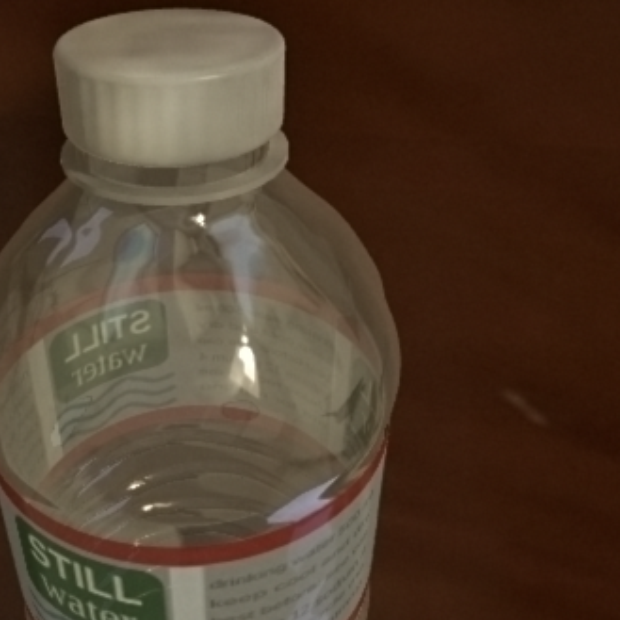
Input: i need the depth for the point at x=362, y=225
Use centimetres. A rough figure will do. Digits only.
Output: 15
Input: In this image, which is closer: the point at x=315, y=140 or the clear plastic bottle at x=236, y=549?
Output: clear plastic bottle at x=236, y=549
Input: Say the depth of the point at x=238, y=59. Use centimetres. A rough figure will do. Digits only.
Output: 9
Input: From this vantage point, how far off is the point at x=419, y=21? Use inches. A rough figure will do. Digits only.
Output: 5
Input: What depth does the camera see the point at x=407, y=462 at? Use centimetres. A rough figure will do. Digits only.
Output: 19
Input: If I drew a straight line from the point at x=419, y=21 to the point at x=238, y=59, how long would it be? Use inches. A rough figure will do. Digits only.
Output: 2
